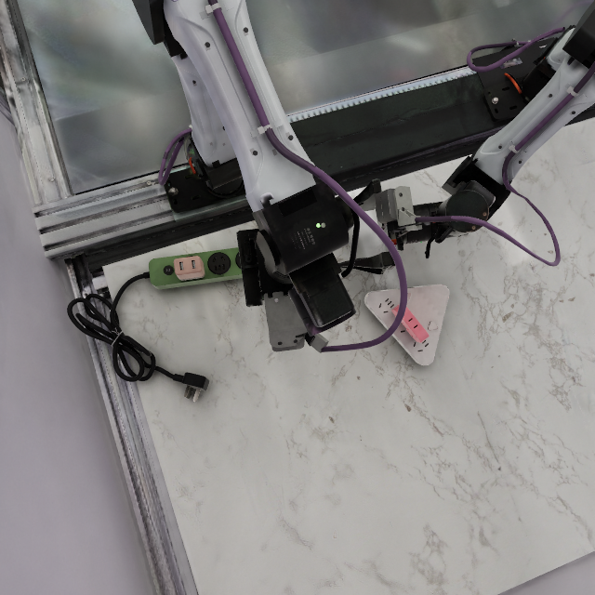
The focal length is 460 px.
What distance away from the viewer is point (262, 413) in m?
0.741

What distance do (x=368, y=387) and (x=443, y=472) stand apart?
184 mm

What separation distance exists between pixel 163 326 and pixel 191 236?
0.161 metres

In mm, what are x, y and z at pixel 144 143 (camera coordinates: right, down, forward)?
(-263, -265, 790)

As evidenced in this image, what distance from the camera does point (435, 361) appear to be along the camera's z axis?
2.560 feet

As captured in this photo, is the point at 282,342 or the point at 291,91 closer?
the point at 282,342

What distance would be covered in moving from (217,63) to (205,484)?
23.55 inches

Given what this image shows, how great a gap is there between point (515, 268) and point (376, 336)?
0.284m

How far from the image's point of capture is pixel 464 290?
0.805 meters

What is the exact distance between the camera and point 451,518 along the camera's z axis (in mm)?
742

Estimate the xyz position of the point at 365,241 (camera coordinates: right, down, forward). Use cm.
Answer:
(11.9, -9.8, 80.3)

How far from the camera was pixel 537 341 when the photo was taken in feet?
2.632

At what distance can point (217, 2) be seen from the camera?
1.157ft

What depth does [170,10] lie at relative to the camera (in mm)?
358

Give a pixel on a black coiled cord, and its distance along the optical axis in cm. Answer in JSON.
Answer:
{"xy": [126, 346], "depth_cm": 72.6}

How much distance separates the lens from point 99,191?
2.535ft

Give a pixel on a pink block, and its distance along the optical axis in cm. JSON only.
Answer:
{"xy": [412, 327], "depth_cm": 69.2}

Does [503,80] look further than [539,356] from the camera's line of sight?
Yes

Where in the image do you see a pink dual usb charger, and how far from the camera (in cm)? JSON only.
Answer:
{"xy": [192, 271], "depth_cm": 69.0}

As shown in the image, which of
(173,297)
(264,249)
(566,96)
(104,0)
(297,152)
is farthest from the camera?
(104,0)
